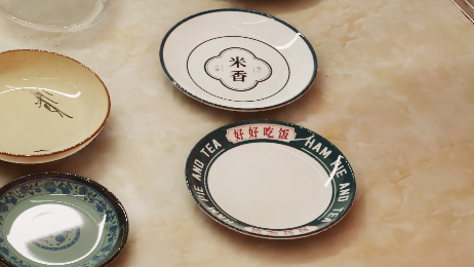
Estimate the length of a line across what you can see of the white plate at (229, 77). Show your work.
True size ≈ 18.0 cm
Opposite edges: (159, 51), (317, 68)
Size in the image = √((317 - 159)² + (68 - 51)²) = 159 px
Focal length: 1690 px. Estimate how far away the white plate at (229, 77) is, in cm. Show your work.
Depth = focal length × true size / size in the image = 1690 × 18.0 / 159 = 191.3 cm
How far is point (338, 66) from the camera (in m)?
1.935
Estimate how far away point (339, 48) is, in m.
1.959
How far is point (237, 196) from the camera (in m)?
1.762
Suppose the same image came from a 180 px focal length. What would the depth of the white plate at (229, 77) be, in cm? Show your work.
Depth = focal length × true size / size in the image = 180 × 18.0 / 159 = 20.4 cm
